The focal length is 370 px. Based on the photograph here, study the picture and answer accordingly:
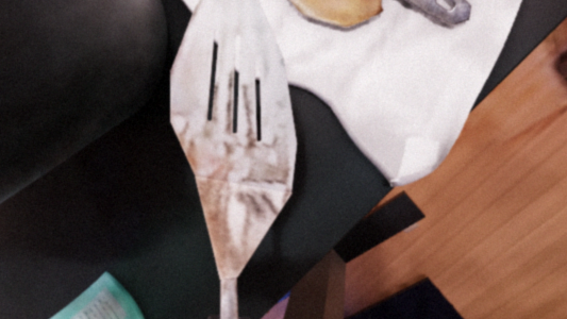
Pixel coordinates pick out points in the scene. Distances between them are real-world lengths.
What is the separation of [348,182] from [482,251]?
92.3 cm

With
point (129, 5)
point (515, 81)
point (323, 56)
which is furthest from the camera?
point (515, 81)

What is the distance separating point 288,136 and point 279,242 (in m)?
0.22

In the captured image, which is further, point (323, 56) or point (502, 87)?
point (502, 87)

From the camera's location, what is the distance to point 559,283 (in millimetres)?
1099

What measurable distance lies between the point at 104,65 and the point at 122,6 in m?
0.05

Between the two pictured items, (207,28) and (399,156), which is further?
(399,156)

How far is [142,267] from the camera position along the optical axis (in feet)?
1.31

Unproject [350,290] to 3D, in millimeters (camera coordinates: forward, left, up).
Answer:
(1199, -190, -412)

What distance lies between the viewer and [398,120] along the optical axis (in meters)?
0.32

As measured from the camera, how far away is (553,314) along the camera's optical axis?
44.10 inches

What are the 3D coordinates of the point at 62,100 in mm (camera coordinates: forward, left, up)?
(173, 113, 30)

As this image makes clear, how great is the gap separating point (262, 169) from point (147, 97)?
8.17 inches

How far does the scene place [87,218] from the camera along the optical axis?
0.40 metres

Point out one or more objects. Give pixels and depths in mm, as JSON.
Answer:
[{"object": "metal spatula", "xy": [248, 175], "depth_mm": 172}]

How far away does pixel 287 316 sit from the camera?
875 millimetres

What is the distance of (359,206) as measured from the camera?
13.48 inches

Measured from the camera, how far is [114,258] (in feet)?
1.32
